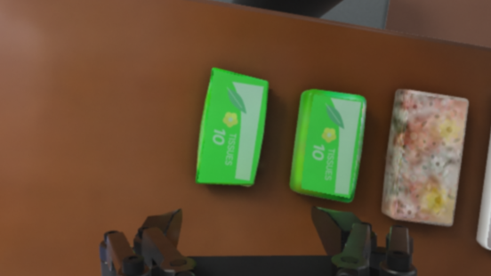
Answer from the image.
**Question:** I'd like the distance from the camera to the green tissue pack located at x=218, y=138.
**Answer:** 29.0cm

**Question:** Measure the width of the green tissue pack located at x=218, y=138 from the image.
**Answer:** 4.9cm

**Question:** What's the physical length of the floral rectangular box located at x=420, y=130?
**Answer:** 10.1cm

**Question:** The green tissue pack located at x=218, y=138 — real length?
**Answer:** 8.3cm

**Question:** Along the viewing direction, how far away is the floral rectangular box located at x=420, y=130?
**Answer:** 30.5cm

